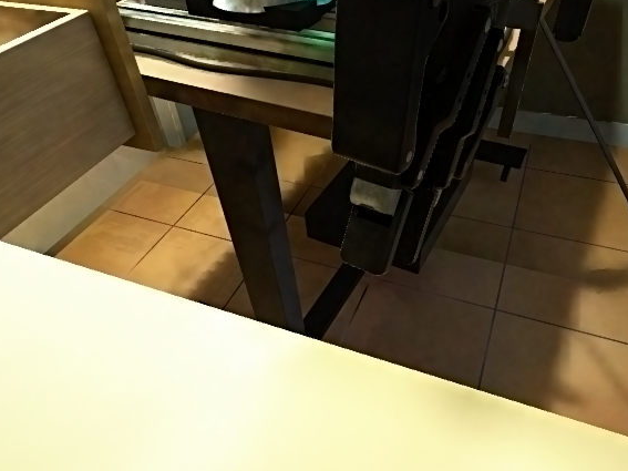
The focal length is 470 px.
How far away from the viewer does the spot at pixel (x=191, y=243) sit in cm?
155 centimeters
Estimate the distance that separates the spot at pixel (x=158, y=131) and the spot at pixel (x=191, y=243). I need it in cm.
93 centimeters
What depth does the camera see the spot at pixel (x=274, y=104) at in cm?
54 centimeters
